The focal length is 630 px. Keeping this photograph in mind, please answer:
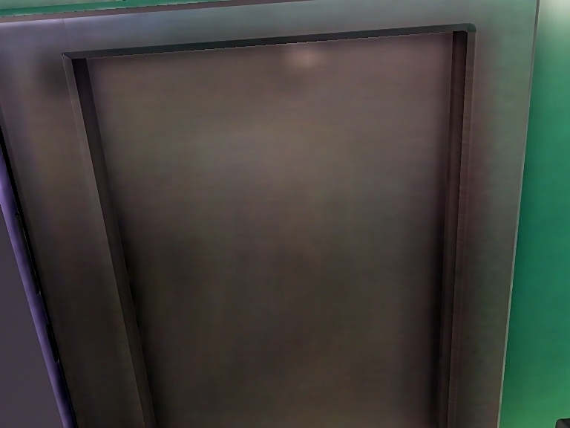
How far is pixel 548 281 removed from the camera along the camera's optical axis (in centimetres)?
17.4

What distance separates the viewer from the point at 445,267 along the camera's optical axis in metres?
0.157

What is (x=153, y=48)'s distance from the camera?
126 mm

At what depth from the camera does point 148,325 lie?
16.2cm

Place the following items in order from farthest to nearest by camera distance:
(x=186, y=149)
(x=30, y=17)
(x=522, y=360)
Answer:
(x=522, y=360) > (x=186, y=149) > (x=30, y=17)

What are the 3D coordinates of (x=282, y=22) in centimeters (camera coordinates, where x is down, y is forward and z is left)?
(-3.8, 12.5, 0.1)

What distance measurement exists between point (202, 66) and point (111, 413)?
0.091 m

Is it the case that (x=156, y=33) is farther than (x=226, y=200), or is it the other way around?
(x=226, y=200)

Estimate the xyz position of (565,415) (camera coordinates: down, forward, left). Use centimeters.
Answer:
(6.2, 19.4, -8.6)

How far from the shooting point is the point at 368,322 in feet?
0.539

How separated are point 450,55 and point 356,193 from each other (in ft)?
0.122

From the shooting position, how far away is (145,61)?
13.5 centimetres

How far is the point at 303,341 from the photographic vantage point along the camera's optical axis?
166 millimetres

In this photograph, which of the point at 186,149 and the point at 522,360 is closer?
the point at 186,149

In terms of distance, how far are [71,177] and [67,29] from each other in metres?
0.031

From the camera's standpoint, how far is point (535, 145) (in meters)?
0.158

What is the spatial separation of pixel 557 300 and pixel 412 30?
94mm

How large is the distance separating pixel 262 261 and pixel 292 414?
0.162 ft

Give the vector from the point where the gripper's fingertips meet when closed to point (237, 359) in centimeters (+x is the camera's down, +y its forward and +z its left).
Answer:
(-0.3, 6.2, 1.2)

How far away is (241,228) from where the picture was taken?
0.499 ft

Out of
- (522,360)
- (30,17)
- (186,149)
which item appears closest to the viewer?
(30,17)

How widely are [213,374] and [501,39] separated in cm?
10.9

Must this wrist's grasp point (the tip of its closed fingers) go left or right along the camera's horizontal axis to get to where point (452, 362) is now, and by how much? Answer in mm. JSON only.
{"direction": "right", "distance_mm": 43}

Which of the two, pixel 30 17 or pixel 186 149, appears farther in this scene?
pixel 186 149

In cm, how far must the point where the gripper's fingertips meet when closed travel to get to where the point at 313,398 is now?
6.9

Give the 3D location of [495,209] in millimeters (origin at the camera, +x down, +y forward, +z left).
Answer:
(-1, 143, -48)
